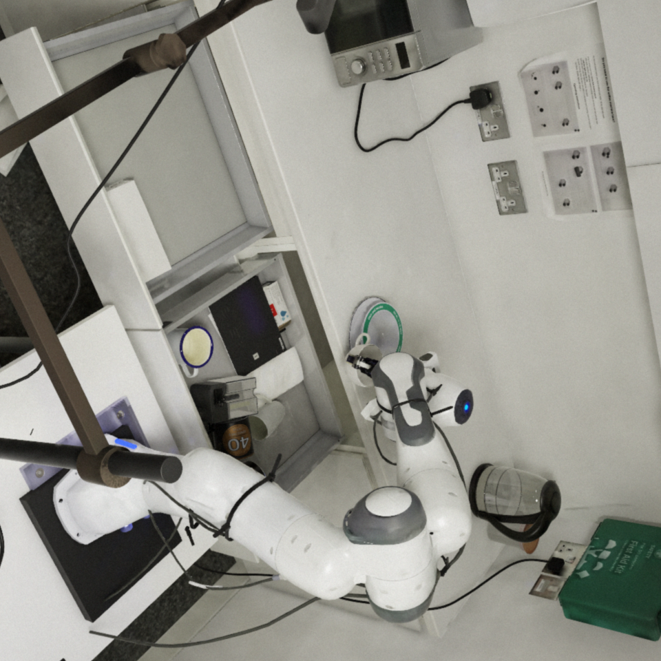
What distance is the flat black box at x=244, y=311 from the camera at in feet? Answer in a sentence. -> I'd estimate 6.4ft.
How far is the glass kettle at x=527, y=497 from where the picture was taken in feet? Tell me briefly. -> Maybe 7.6ft.
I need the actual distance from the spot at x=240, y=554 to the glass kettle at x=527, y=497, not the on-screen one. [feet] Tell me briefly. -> About 2.9ft apart.
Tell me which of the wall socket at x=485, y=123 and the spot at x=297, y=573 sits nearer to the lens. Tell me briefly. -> Should be the spot at x=297, y=573.
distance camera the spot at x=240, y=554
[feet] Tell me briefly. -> Around 6.2ft.
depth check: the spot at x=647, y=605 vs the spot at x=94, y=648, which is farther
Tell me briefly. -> The spot at x=647, y=605, by depth.
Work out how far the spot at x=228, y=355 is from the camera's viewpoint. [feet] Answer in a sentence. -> I'd estimate 6.4ft.
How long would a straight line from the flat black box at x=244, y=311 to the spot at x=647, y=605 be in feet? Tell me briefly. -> Around 4.1ft, point to point.
